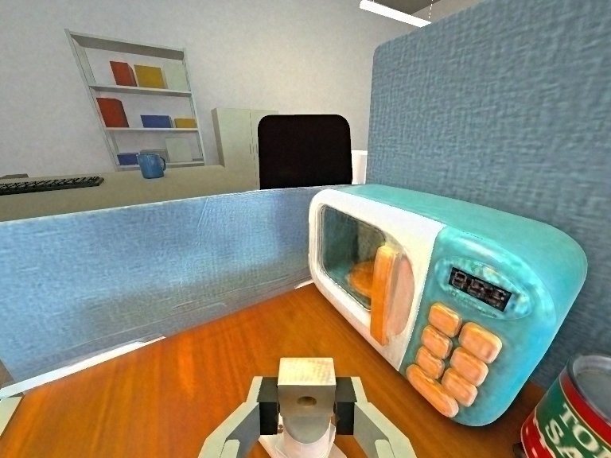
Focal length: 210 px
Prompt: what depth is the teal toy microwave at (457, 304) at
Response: 139 millimetres.

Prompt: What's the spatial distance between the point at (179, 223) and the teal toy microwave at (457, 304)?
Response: 388 millimetres.

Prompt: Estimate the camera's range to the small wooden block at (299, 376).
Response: 110 millimetres.

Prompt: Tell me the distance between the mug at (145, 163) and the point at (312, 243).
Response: 941 millimetres.

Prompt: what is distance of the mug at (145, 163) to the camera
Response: 884 millimetres.

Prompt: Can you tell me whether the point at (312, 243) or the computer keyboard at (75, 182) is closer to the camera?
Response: The point at (312, 243).

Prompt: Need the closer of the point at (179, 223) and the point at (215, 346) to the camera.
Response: The point at (215, 346).

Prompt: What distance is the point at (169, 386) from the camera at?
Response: 195 millimetres.

